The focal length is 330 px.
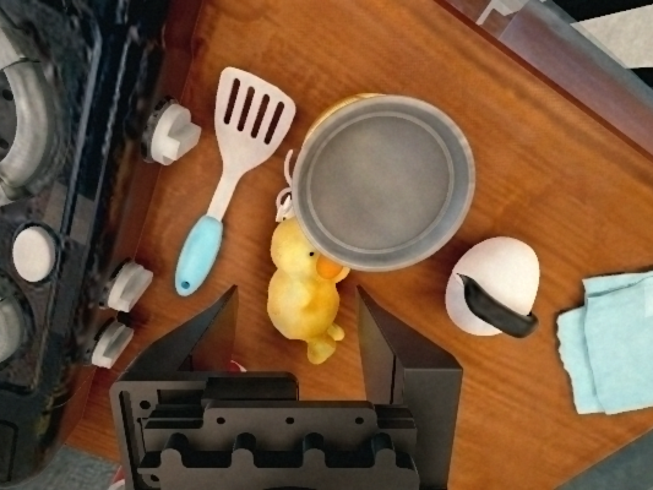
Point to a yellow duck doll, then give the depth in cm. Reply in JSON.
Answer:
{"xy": [305, 317], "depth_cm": 16.7}

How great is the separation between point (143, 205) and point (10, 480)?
9.13 inches

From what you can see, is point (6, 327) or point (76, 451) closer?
point (6, 327)

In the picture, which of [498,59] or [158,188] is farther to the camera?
[158,188]

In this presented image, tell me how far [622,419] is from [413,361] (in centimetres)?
24.9

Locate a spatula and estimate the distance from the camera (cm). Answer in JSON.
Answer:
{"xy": [200, 250], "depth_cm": 18.2}

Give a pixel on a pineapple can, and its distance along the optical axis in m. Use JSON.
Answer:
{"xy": [382, 183], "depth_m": 0.127}

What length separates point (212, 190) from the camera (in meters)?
0.177

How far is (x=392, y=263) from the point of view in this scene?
13.6cm

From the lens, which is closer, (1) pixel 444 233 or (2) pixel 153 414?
(2) pixel 153 414

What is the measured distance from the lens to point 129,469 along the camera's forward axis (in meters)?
0.111

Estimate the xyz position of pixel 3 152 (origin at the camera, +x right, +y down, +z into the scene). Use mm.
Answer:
(-129, -37, 124)

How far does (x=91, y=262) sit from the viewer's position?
14.7 centimetres

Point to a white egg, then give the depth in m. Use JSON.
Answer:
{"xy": [488, 279], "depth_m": 0.168}

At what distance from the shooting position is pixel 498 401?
0.821 ft

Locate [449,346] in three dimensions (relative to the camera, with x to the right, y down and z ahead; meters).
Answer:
(0.080, 0.067, 0.227)

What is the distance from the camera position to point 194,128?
15.3 centimetres

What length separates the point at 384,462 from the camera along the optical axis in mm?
95

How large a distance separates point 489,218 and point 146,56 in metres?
0.177

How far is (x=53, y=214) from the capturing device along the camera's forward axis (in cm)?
13.8

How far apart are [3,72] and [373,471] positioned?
0.595 ft
